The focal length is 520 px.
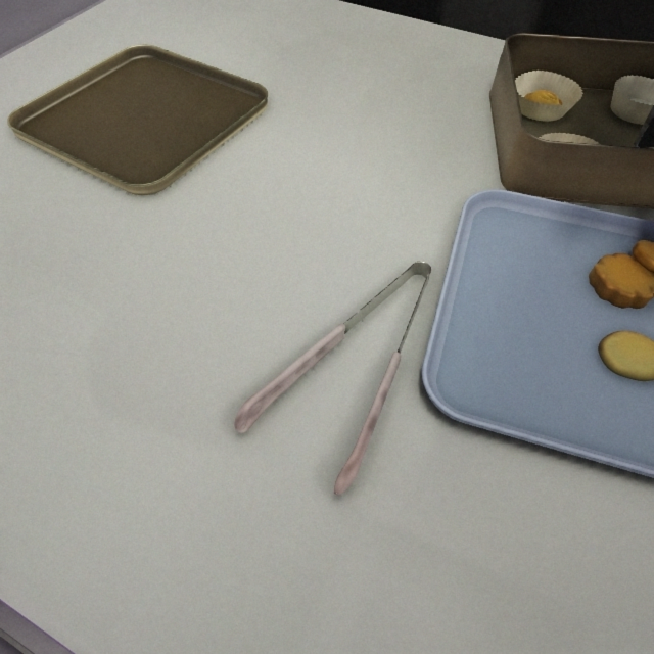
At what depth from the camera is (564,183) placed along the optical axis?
431mm

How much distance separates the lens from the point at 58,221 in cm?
42.3

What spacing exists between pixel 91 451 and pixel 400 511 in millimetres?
183

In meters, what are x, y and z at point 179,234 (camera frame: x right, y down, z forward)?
(-0.118, -0.074, 0.415)

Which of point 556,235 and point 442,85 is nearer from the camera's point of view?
point 556,235

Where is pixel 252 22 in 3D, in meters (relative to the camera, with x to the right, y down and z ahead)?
(-0.091, -0.372, 0.635)

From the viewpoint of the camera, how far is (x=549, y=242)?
0.408m

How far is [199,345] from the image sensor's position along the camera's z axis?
352 mm

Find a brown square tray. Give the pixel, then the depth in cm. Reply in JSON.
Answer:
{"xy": [106, 124], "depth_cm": 50.2}

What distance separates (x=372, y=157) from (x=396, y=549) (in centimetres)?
34.1

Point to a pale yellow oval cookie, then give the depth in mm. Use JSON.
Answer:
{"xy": [632, 347], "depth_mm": 340}

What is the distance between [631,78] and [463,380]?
15.90 inches

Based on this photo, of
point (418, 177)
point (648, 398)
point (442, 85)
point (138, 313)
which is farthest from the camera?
point (442, 85)

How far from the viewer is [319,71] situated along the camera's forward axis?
1.867 ft

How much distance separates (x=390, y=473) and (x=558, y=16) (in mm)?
1379

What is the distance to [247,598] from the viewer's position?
0.262m

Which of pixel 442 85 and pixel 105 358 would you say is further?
pixel 442 85

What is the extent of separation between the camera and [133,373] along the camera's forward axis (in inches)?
13.33

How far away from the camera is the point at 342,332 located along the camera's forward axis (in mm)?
347

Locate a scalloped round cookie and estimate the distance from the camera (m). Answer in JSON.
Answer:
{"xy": [626, 277], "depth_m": 0.369}
